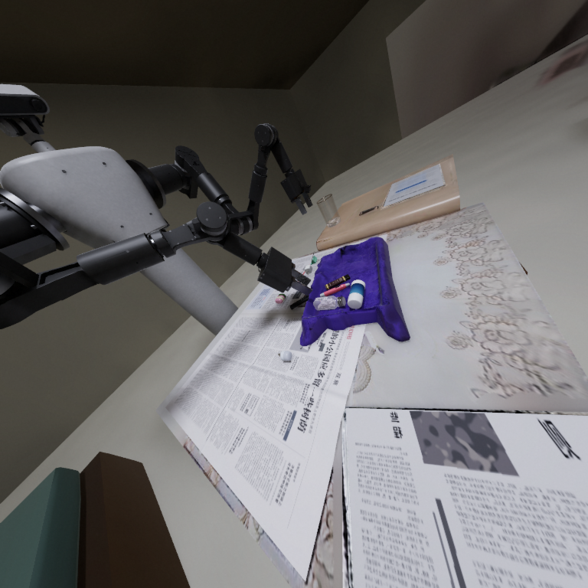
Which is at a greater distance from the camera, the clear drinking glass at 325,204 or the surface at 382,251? The clear drinking glass at 325,204, I'd say.
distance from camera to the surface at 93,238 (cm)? 55.2 cm.
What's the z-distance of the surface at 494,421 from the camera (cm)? Close to 20.4 cm.
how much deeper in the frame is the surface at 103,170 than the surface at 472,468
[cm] The surface at 103,170 is 35.8 cm farther back.
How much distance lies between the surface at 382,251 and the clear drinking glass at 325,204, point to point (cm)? About 43.1 cm apart.
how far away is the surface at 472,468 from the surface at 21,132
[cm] 120.8 cm
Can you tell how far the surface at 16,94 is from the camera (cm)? Looks like 45.6 cm.
